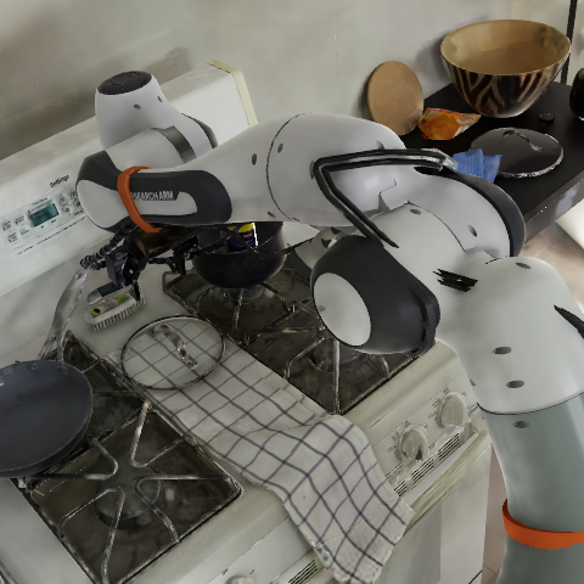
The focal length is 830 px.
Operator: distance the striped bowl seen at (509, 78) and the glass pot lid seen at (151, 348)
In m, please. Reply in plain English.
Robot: It's about 1.12 m.
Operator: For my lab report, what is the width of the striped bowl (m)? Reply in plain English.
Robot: Just about 0.30 m.
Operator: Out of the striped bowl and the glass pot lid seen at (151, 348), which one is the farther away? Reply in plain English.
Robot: That's the striped bowl.
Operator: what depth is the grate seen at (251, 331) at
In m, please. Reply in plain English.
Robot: Estimated at 1.30 m.
